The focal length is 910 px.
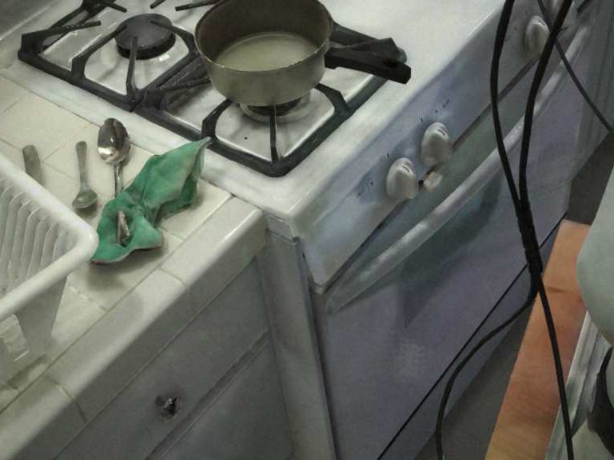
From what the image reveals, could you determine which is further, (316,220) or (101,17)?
(101,17)

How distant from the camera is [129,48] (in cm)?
121.1

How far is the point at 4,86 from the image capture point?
45.49 inches

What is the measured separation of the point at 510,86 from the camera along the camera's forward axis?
1.271 metres

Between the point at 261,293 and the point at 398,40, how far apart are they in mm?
372

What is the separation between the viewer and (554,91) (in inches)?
51.43

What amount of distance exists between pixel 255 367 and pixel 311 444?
9.91 inches

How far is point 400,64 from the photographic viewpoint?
99.5 cm

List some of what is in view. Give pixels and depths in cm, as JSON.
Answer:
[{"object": "stove knob", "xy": [438, 137], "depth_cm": 110.5}, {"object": "spoon", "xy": [115, 151], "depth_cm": 105.3}, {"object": "green cloth", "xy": [144, 208], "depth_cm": 97.4}, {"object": "small pan", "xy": [265, 53], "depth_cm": 112.0}, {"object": "white dish rack", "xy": [66, 246], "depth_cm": 82.1}, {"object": "stove grate", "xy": [188, 80], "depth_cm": 114.3}]

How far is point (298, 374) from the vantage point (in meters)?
1.200

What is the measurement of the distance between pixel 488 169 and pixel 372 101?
0.699 ft

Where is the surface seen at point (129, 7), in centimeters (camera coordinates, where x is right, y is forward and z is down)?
(-25.5, 131.0, -32.1)

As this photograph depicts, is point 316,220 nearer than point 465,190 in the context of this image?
Yes

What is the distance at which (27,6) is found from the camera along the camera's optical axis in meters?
1.276

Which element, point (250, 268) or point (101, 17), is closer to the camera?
point (250, 268)

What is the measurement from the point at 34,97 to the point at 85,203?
8.52 inches

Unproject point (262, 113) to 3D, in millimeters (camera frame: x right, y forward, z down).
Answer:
(-55, 1118, -144)

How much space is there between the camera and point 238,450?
1.197 meters
